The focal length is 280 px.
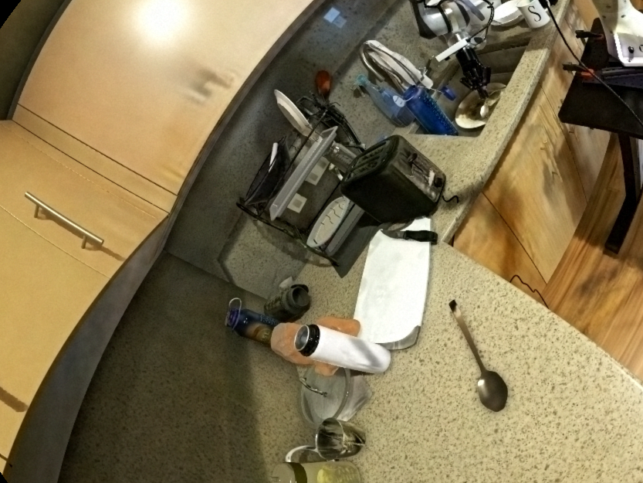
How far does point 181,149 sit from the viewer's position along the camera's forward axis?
0.69 m

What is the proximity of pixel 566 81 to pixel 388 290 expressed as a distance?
40.02 inches

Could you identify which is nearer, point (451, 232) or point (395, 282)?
point (451, 232)

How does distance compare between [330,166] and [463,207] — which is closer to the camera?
[463,207]

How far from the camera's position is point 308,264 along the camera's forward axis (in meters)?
1.20

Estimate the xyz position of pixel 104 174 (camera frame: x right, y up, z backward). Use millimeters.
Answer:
(-660, 208, -642)

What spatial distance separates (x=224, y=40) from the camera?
61.2 cm

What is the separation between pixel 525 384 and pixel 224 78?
0.97 metres

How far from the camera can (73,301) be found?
0.27 metres

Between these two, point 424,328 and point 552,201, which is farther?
point 552,201

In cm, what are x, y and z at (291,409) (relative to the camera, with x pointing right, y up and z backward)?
(-9.0, -47.5, -67.8)

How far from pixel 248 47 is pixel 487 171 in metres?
0.74

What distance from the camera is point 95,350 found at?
376 millimetres

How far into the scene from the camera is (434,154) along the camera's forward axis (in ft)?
2.61

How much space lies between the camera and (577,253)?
884 mm

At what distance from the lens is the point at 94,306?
0.31 m

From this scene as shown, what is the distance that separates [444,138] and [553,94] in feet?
1.48
